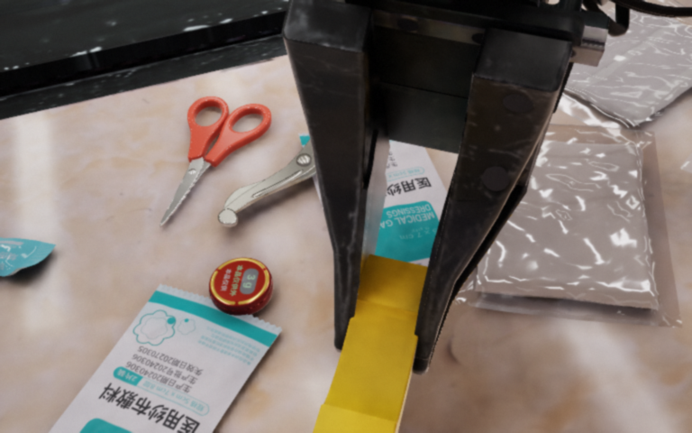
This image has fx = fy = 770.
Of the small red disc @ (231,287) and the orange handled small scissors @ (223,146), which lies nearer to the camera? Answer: small red disc
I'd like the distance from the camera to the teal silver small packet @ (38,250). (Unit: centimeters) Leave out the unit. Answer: 35.1
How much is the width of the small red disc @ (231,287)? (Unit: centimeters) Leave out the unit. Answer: 2.7
